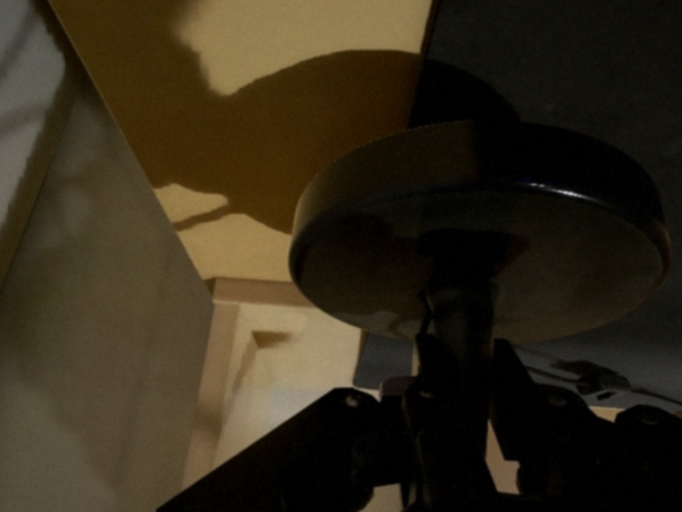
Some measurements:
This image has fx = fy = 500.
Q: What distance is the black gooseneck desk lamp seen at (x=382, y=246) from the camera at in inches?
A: 5.8
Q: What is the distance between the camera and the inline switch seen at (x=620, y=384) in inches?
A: 14.4
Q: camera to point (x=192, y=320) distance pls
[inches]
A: 24.3
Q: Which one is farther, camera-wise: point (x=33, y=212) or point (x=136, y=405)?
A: point (x=33, y=212)
